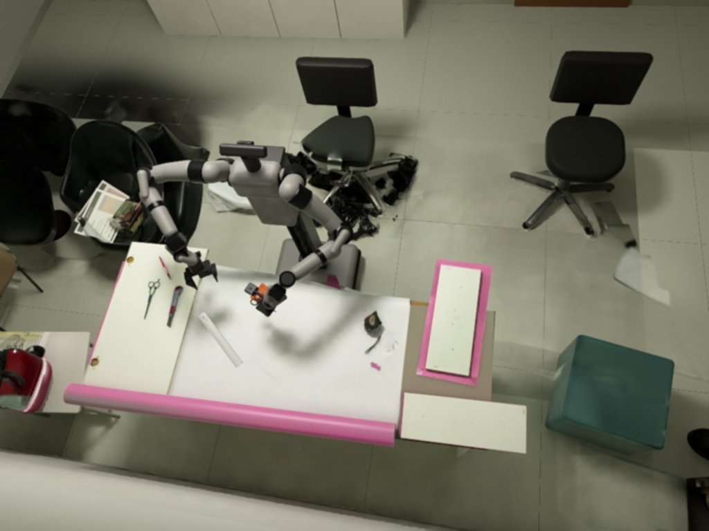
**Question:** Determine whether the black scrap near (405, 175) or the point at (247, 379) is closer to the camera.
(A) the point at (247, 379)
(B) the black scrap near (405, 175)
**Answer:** A

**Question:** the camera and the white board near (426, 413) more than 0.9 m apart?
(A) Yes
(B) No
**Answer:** A

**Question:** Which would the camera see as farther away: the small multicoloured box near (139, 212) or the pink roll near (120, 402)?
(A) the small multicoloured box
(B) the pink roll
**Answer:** A

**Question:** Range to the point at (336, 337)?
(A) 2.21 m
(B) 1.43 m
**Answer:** A

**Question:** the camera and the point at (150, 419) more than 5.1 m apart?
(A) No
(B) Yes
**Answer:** A

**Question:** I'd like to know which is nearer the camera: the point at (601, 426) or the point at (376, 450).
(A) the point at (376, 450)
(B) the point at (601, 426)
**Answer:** B

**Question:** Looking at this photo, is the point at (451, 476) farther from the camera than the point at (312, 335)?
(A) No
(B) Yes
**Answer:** B

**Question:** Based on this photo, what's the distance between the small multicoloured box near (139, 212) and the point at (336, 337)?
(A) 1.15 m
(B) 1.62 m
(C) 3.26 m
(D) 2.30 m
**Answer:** B

